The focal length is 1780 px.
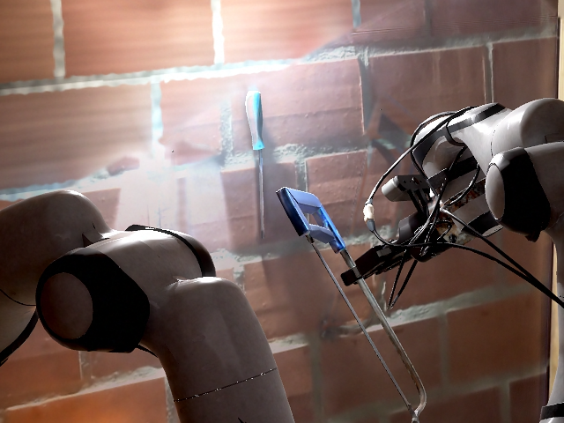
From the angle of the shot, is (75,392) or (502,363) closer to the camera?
(75,392)

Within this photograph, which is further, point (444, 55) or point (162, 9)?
point (444, 55)

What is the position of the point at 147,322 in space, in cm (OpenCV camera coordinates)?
(-13.4, 11.1, 177.6)

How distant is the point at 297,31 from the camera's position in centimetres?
294.4

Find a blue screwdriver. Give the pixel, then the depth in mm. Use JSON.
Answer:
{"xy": [256, 115], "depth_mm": 2854}

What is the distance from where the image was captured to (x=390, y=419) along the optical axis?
3.131 metres

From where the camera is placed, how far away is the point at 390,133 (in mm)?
3096

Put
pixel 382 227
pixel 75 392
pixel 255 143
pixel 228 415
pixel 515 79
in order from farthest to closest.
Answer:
pixel 515 79 > pixel 382 227 > pixel 255 143 > pixel 75 392 > pixel 228 415

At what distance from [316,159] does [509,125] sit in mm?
728

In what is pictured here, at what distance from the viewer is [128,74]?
107.20 inches

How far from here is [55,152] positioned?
2642mm

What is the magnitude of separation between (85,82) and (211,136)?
0.840 ft

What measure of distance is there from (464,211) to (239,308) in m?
0.862

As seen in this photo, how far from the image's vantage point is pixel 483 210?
2561mm

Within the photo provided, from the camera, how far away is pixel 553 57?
11.064 feet

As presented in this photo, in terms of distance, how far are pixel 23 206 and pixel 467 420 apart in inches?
61.67

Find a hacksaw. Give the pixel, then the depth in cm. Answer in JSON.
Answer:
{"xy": [298, 203], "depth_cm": 274.7}

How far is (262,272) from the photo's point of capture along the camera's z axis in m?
2.918

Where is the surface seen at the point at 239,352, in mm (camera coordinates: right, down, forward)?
(-42, 138, 1753)
